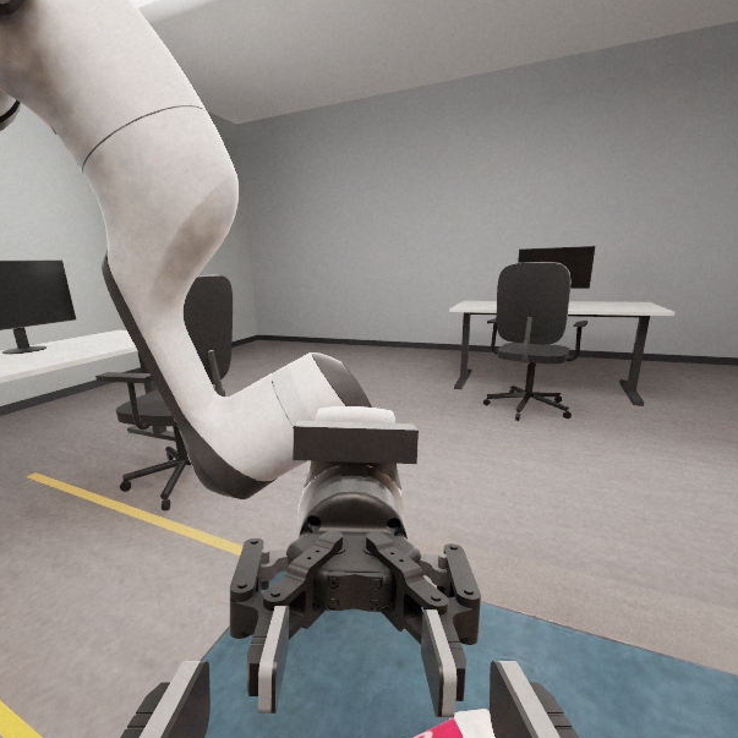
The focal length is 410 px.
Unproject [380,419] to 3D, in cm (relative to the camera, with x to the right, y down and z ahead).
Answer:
(0.7, 4.1, 31.8)

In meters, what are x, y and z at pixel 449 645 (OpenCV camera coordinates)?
(0.034, 0.120, 0.170)

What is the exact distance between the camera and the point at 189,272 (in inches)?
13.37

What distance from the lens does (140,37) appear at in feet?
0.941

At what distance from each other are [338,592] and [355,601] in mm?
11

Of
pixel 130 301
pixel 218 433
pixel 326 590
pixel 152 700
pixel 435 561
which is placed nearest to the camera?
pixel 152 700

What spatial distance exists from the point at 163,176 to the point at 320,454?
0.229 meters

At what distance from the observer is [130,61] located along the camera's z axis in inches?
10.97

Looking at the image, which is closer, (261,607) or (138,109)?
(261,607)

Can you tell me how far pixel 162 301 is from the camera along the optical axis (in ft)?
1.090

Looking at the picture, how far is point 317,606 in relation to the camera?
0.221 meters

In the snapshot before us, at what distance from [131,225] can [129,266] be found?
31 millimetres

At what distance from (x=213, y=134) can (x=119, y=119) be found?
0.066 metres

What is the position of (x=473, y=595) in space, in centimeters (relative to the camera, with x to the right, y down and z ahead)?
(5.2, 11.5, 20.1)

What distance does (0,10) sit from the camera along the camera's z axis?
0.229 metres

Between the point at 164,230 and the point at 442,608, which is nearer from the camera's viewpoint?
the point at 442,608

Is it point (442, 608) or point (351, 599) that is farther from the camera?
point (351, 599)

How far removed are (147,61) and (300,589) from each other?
35.5 centimetres

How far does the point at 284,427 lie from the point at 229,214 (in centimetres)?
18.7

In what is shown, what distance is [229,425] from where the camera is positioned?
365mm

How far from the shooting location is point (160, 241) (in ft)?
1.014

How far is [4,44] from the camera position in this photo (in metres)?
0.253

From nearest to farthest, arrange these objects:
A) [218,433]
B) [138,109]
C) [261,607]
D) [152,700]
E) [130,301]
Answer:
[152,700] → [261,607] → [138,109] → [130,301] → [218,433]
